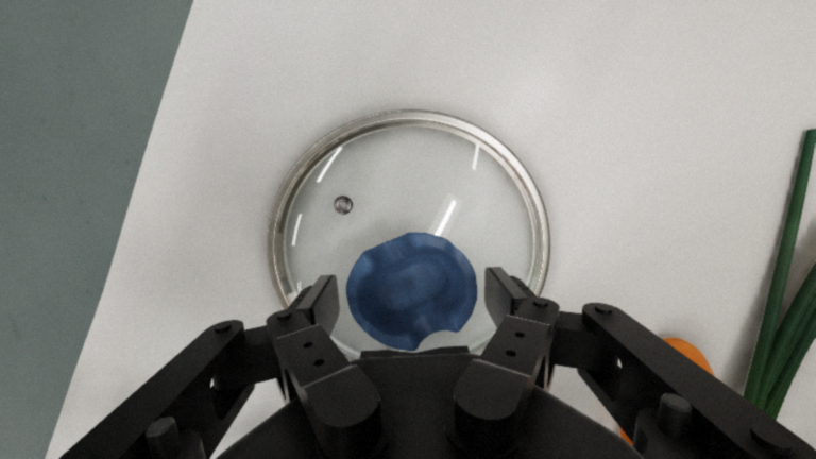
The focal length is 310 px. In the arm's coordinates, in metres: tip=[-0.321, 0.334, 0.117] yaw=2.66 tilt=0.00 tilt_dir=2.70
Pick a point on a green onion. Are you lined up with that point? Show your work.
Green onion: at (776, 349)
Going straight down, the gripper lands at: (410, 274)
Error right in the picture ≈ 0.233 m
Error up in the picture ≈ -0.068 m
Picture right, in the arm's axes = (cos(yaw), sin(yaw)) = (cos(2.66), sin(2.66)) = (-0.886, 0.463)
Picture up, in the arm's axes = (-sin(yaw), cos(yaw)) = (-0.463, -0.886)
Move = error right × picture right + error up × picture up = 0.233 × (-0.886, 0.463) + (-0.068) × (-0.463, -0.886) = (-0.175, 0.168) m
Goal = tip + move = (-0.321, 0.334) + (-0.175, 0.168) = (-0.496, 0.502) m
Length of the move = √((-0.175)² + 0.168²) = 0.243 m
Lined up (within 0.02 m)? 0.243 ≥ 0.02, so no
